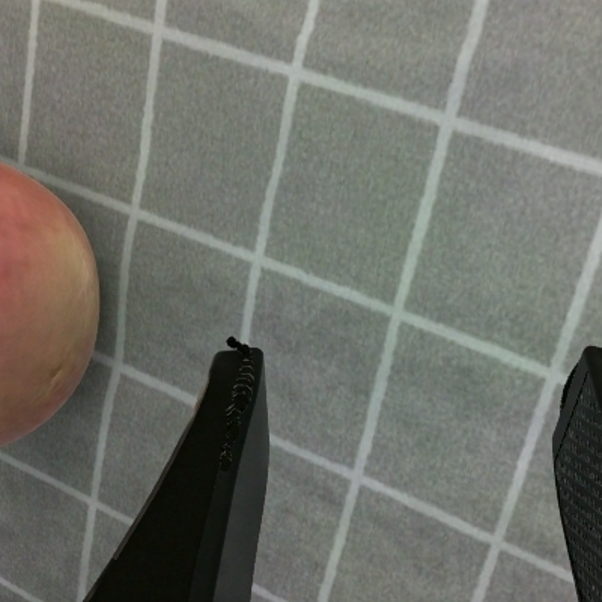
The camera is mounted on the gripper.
Which is closer to the end-of-arm tool, the surface at (291, 26) or the surface at (35, 166)?
Answer: The surface at (291, 26)
Work out how far the gripper fingertips are from the surface at (301, 557). Give it in inches.
Answer: 5.8 inches
